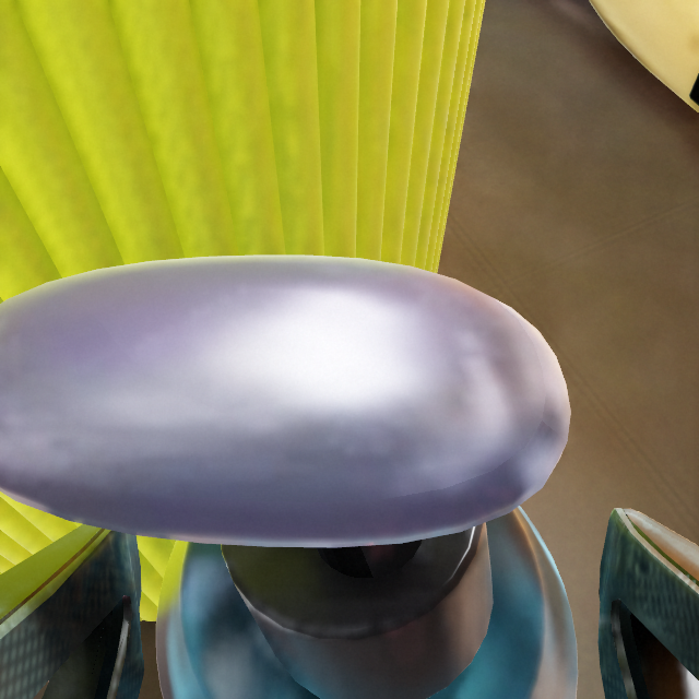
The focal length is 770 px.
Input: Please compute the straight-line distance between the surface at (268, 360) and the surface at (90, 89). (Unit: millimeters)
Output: That's roughly 48 millimeters.
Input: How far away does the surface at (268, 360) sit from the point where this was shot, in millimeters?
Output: I'd estimate 68 millimeters.
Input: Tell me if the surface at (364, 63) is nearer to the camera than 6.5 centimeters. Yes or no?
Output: no
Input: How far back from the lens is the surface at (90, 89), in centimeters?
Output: 9.4 centimeters, roughly.
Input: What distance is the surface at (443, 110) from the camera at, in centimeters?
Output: 16.5 centimeters or so.
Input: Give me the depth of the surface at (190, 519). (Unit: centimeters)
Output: Roughly 6.5 centimeters.
